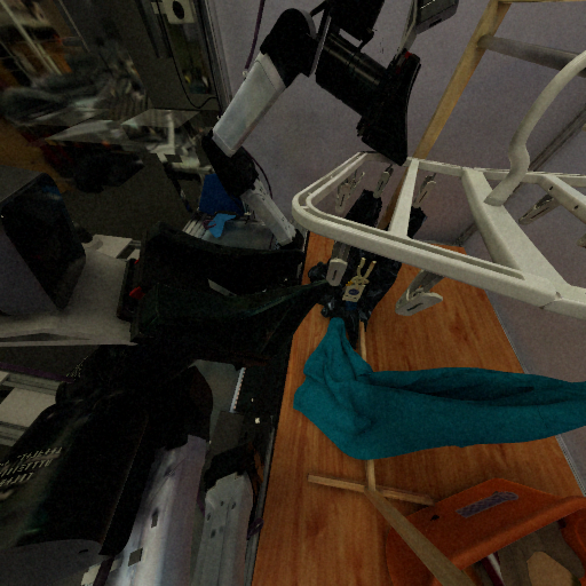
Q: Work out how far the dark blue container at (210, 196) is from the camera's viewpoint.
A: about 0.849 m
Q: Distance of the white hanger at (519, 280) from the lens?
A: about 0.107 m
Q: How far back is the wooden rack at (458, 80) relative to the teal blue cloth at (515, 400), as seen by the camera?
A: about 0.076 m
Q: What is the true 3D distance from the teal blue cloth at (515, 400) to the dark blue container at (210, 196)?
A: about 1.081 m
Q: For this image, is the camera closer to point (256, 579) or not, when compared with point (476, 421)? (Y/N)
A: N
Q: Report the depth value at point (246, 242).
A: about 0.830 m
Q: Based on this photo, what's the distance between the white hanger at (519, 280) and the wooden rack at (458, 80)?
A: about 0.386 m
